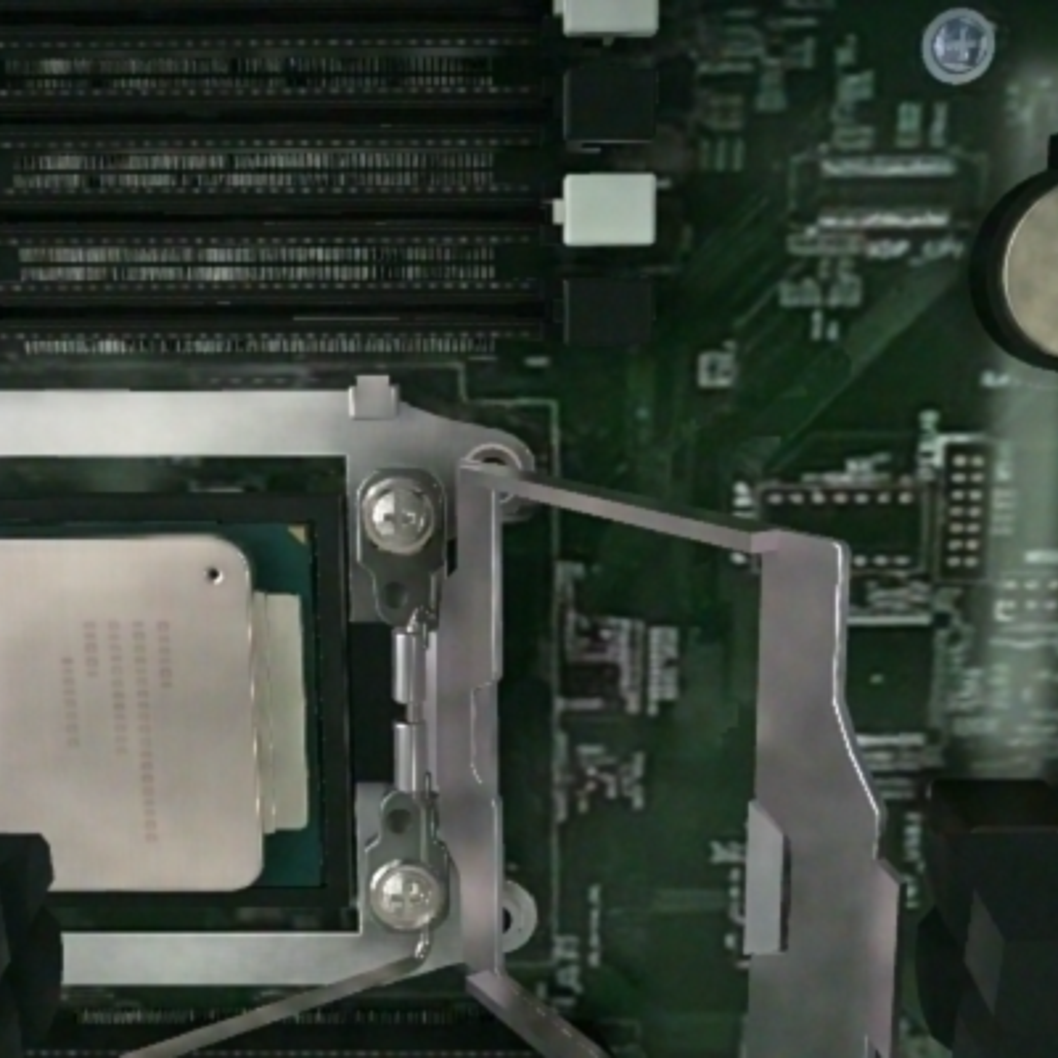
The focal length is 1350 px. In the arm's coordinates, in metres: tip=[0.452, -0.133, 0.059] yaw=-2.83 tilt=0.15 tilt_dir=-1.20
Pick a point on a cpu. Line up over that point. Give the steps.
Cpu: pixel (75, 667)
Going straight down, the gripper lands at: (496, 757)
Offset right in the picture ≈ -0.049 m
Offset up in the picture ≈ 0.007 m
Picture right, in the arm's axes = (cos(yaw), sin(yaw)) = (cos(-2.83), sin(-2.83)) = (-0.952, -0.307)
Picture up, in the arm's axes = (-sin(yaw), cos(yaw)) = (0.307, -0.952)
Move = offset right × picture right + offset up × picture up = -0.049 × (-0.952, -0.307) + 0.007 × (0.307, -0.952) = (0.049, 0.008) m
New position = tip + move = (0.452, -0.133) + (0.049, 0.008) = (0.501, -0.125) m
Distance to move = √(0.049² + 0.008²) = 0.050 m
Already lined up (within 0.02 m)? 0.050 ≥ 0.02, so no
